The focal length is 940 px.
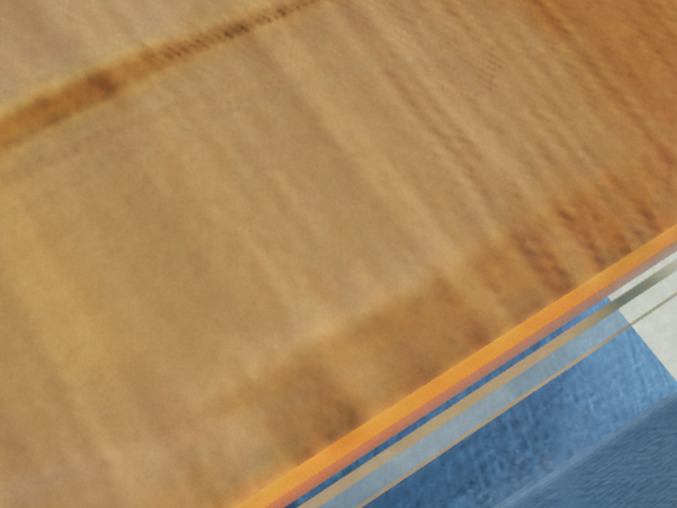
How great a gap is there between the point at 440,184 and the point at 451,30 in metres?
0.03

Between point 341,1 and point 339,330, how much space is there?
5.3cm

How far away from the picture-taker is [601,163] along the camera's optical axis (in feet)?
0.47

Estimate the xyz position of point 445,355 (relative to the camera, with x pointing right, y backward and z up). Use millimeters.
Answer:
(13, -125, -13)

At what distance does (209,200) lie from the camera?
126mm

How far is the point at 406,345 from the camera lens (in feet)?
0.41

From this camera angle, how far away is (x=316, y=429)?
4.61 inches

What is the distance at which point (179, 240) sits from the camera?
12.3 centimetres

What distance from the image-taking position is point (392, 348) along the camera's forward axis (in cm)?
12.3

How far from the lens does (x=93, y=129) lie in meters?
0.13

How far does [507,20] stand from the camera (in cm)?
14.9

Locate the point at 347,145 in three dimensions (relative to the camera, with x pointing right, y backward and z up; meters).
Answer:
(0.001, -0.134, 0.016)

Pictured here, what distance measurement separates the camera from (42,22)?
131 millimetres

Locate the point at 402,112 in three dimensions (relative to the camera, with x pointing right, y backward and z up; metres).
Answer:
(0.009, -0.138, 0.021)
